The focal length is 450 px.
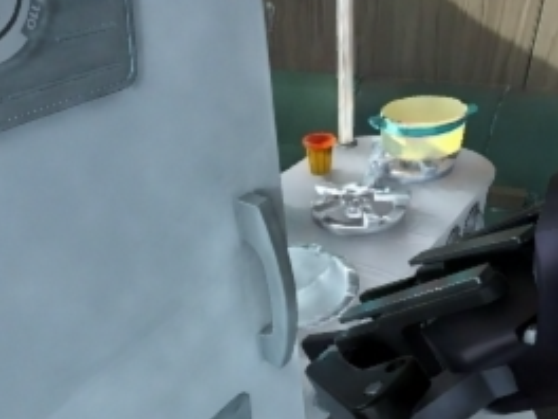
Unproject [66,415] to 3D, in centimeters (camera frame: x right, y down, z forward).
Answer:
(-9.8, 9.4, 19.2)

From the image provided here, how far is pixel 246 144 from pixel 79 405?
0.496 ft

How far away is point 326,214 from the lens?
24.55 inches

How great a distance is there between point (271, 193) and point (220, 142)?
0.051m

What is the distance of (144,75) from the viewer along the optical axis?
187 millimetres

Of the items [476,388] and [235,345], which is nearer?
[476,388]

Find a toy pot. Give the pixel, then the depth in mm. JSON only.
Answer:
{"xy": [402, 134], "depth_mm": 699}

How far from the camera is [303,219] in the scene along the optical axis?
2.139ft

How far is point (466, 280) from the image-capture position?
130mm

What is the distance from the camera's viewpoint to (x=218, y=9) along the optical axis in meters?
0.208

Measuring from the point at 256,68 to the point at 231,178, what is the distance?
54mm

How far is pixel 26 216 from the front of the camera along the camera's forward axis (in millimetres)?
162

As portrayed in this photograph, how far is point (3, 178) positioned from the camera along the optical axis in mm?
154

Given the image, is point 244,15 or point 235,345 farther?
point 235,345

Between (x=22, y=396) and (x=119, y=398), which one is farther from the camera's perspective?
(x=119, y=398)

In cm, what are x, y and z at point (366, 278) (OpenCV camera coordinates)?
(10.1, 8.1, 52.0)

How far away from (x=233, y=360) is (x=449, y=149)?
0.543 m

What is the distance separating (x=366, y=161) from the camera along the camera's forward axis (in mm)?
797
